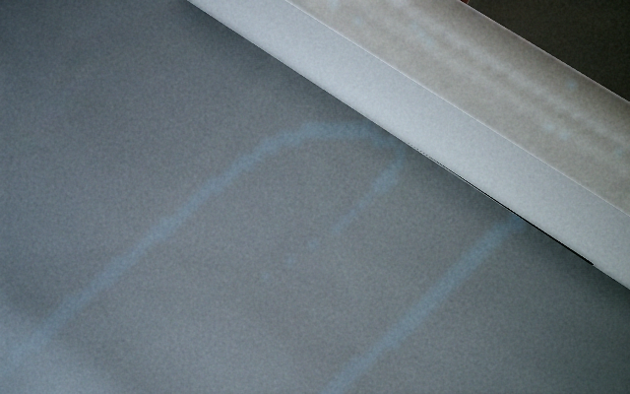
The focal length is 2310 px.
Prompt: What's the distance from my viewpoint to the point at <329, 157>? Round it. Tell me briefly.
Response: About 20 inches from the camera.

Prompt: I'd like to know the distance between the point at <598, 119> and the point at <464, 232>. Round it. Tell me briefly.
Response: About 7 inches apart.

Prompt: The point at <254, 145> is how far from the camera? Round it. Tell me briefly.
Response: About 21 inches from the camera.

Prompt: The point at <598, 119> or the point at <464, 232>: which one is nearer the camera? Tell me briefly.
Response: The point at <598, 119> is closer.

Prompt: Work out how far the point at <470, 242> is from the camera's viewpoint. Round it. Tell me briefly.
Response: The point at <470, 242> sits about 20 inches away.

